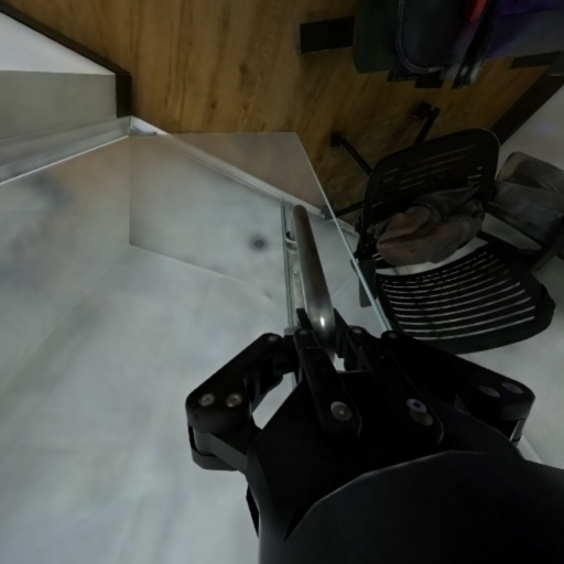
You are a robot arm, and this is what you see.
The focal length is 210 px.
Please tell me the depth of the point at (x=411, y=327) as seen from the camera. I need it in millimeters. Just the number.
714
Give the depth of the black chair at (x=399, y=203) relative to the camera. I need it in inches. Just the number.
30.7
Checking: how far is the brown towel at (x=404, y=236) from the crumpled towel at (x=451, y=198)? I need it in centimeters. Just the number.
20.8
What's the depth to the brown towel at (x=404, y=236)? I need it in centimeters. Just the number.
74.0
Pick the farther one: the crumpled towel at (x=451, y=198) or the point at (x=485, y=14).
crumpled towel at (x=451, y=198)
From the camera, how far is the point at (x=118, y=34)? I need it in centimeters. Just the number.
77.6
